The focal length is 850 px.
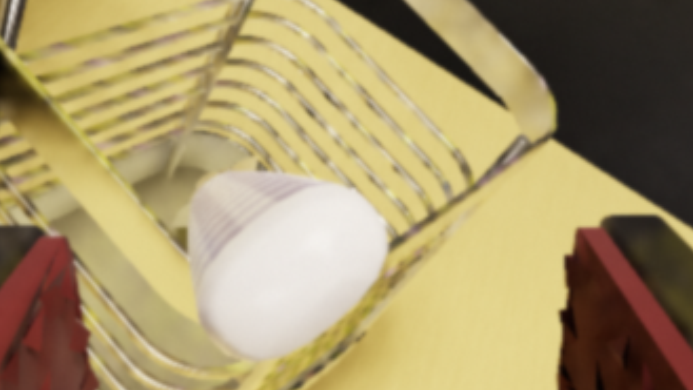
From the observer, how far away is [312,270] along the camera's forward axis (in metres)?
0.057

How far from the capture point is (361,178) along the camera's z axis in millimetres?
296

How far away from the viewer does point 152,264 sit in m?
0.116

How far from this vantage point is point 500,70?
0.608ft

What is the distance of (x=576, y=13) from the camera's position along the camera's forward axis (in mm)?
473

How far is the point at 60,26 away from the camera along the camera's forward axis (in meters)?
0.275
